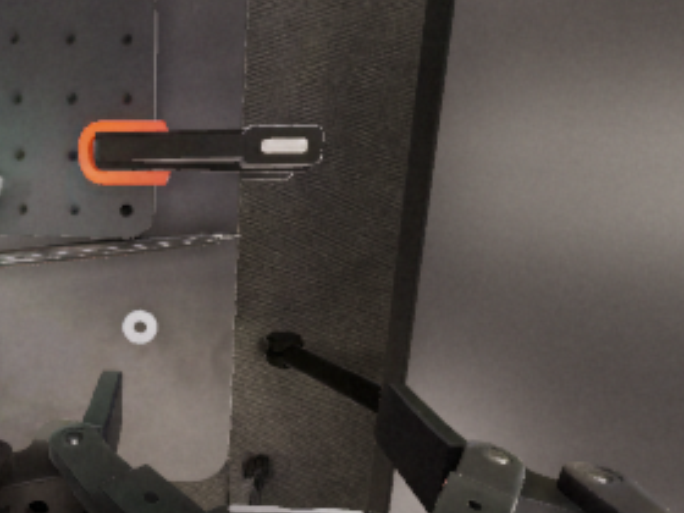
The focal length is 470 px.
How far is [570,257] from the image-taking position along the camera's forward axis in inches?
12.69

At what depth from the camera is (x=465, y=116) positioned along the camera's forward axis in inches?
11.41

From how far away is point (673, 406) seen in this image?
1.177 feet

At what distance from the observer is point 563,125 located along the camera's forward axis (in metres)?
0.308

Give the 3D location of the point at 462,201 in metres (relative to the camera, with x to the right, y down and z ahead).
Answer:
(0.051, -0.028, 0.297)

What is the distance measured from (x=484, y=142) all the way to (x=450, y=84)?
0.118ft

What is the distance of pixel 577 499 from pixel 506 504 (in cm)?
3.0

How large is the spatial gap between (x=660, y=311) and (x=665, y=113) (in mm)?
107

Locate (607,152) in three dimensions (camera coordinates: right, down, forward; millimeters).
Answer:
(119, -52, 318)

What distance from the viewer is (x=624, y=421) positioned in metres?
0.351

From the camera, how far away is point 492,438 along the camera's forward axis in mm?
328

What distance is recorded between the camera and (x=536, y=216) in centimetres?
31.2

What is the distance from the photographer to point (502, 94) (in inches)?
11.59

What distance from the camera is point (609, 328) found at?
1.106 ft

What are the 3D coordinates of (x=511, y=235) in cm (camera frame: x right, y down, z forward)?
(7.6, -0.9, 30.9)
